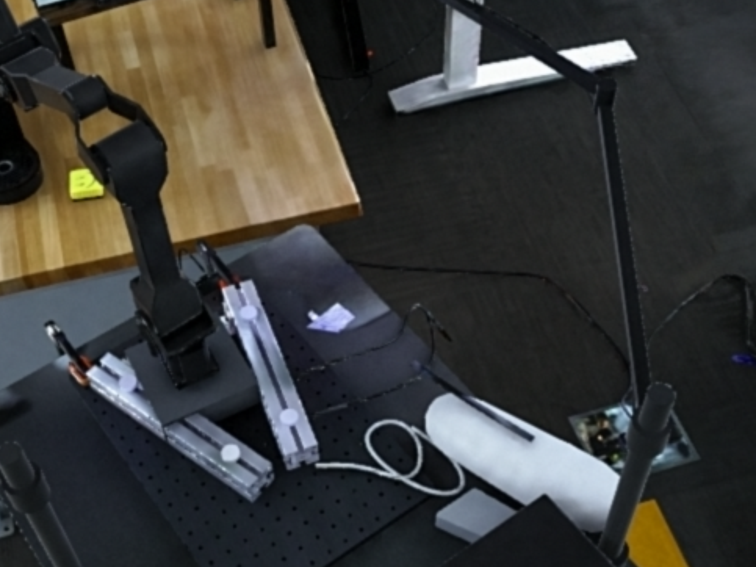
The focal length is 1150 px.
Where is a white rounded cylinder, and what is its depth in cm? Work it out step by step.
Pixel: (562, 476)
Edges: (488, 481), (521, 420)
Span in pixels = √((521 − 488)² + (481 − 420)²) = 69 px
Real span ≈ 8.8 cm
Depth = focal length × real span / span in pixels = 1150 × 8.8 / 69 = 146.7 cm
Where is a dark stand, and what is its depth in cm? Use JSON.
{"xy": [82, 3], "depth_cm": 184.1}
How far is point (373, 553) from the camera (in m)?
1.447
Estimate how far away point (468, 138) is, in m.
2.941
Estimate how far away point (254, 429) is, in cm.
154.9
